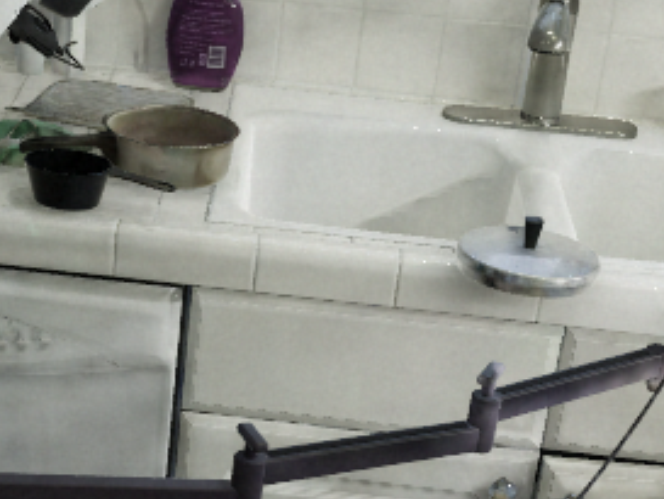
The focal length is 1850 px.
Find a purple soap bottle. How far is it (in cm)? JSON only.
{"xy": [215, 35], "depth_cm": 248.3}
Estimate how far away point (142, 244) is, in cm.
203.4
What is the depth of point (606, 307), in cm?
201.8
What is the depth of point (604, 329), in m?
2.030
